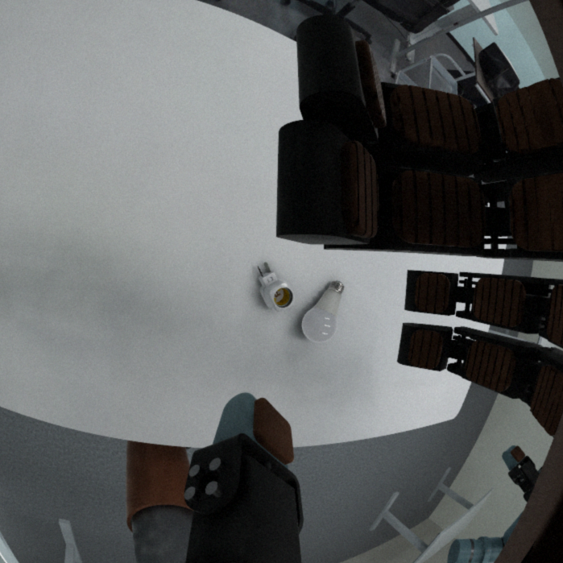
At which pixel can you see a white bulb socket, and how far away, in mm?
(275, 297), 446 mm

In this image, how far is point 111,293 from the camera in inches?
13.87

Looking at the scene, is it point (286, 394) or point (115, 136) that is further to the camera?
point (286, 394)

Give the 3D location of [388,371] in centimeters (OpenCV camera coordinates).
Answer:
(25.9, 21.8, 61.7)

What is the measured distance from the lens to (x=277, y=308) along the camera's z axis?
1.380 ft

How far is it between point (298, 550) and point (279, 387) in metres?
0.464

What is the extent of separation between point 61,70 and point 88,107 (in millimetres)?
103

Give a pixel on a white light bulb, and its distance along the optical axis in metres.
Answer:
(322,324), 0.440 metres

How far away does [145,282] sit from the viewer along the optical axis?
1.221 feet

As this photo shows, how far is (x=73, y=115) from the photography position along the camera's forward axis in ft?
0.925

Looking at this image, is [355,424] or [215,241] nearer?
[215,241]

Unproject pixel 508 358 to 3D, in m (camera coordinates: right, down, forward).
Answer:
(0.085, 0.029, 0.077)

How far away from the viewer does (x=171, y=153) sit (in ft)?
1.179

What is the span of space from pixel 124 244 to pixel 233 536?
0.393 metres

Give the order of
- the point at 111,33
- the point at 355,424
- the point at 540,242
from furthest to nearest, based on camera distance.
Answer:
the point at 355,424
the point at 111,33
the point at 540,242

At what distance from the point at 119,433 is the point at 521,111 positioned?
0.564m

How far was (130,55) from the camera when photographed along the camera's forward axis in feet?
0.972

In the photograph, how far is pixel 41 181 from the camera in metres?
0.280

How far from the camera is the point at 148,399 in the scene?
0.392 metres
